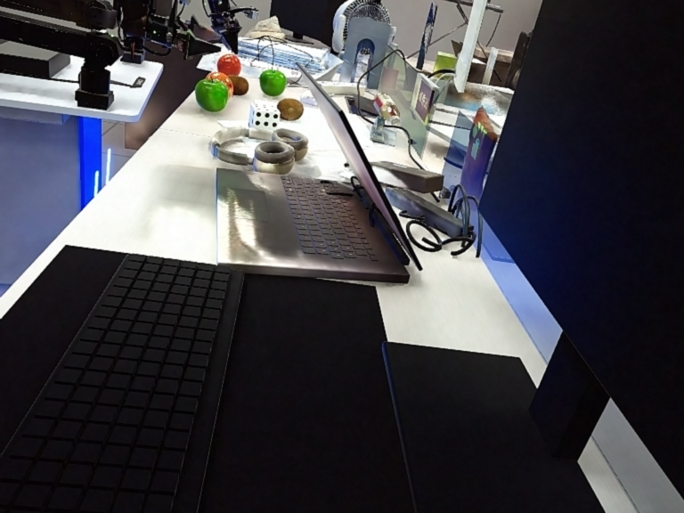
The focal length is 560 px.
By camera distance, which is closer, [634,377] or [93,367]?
[634,377]

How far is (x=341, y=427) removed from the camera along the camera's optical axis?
49.2 cm

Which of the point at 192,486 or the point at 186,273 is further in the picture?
the point at 186,273

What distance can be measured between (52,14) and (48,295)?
0.827m

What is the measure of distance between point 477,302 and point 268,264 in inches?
11.20

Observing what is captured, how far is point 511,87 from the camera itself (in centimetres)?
265.6

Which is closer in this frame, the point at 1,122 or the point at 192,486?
the point at 192,486

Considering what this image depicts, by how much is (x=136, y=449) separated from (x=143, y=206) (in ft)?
1.627

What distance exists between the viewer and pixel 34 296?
578 millimetres

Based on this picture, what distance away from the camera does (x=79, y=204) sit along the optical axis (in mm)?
1525

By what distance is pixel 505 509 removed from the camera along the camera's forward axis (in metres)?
0.432

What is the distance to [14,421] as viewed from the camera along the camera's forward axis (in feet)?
1.416

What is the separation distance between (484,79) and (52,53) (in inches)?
58.55

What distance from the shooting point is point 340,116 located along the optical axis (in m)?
0.629

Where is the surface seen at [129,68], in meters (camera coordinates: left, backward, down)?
(0.638, -1.677, -0.566)

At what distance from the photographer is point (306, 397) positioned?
20.39 inches

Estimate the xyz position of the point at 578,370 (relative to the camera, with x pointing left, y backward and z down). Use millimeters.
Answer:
(-200, -472, 96)
